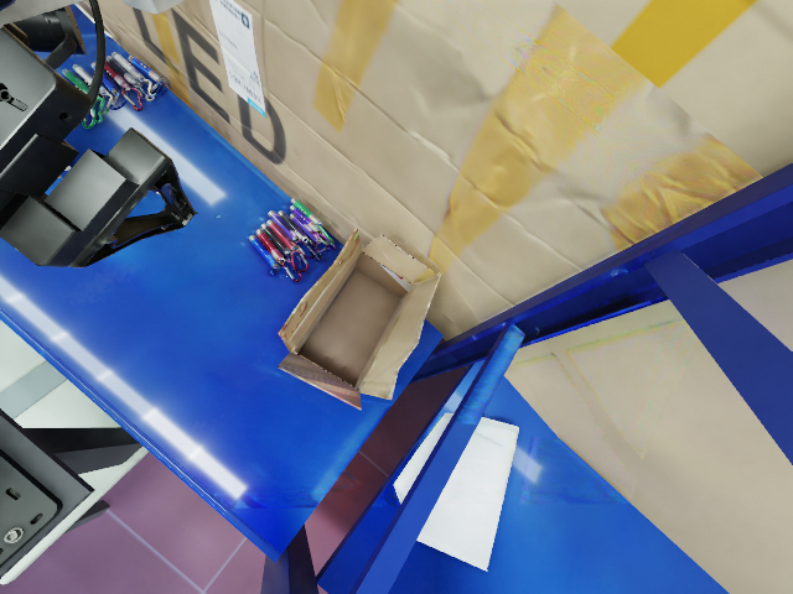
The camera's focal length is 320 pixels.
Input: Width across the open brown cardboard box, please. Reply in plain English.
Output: Best guess: 6.3 in.
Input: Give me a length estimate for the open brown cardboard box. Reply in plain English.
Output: It's about 9.0 in long.
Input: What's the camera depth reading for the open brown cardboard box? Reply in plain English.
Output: About 20.9 in.
